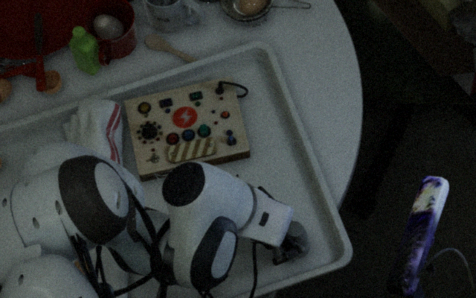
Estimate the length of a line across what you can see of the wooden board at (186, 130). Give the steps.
Actual size ≈ 19.6 cm
Endpoints: (132, 143), (242, 117)
Size in the image = sqrt((242 - 132)^2 + (143 - 117)^2) = 113 px
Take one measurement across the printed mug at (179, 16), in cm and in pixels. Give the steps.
Actual size ≈ 11.0 cm
Endpoints: (147, 16), (206, 16)
Size in the image = 206 - 147 = 59 px
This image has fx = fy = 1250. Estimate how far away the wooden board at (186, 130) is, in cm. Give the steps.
Depth = focal length * actual size / size in the image = 1250 * 19.6 / 113 = 216.8 cm
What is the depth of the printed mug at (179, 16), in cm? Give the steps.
Depth = focal length * actual size / size in the image = 1250 * 11.0 / 59 = 233.1 cm
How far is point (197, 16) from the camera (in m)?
2.294
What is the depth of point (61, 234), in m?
1.394
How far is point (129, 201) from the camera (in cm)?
144.7
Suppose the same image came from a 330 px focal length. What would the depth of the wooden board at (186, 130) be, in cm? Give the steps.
Depth = focal length * actual size / size in the image = 330 * 19.6 / 113 = 57.2 cm
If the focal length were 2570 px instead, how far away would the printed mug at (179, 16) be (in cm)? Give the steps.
Depth = focal length * actual size / size in the image = 2570 * 11.0 / 59 = 479.2 cm
